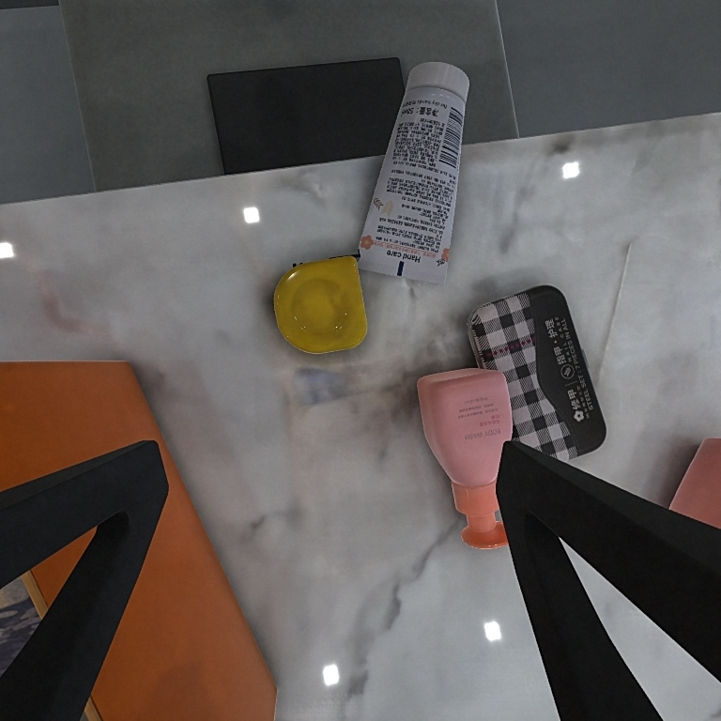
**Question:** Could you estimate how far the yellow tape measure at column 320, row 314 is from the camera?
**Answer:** 20.7 cm

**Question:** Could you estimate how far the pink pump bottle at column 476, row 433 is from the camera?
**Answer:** 19.7 cm

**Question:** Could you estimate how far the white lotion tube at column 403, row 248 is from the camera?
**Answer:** 22.5 cm

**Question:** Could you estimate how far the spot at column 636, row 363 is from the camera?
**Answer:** 25.0 cm

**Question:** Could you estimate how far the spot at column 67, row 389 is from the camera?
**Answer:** 15.2 cm

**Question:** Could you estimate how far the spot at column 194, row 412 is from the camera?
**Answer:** 21.9 cm

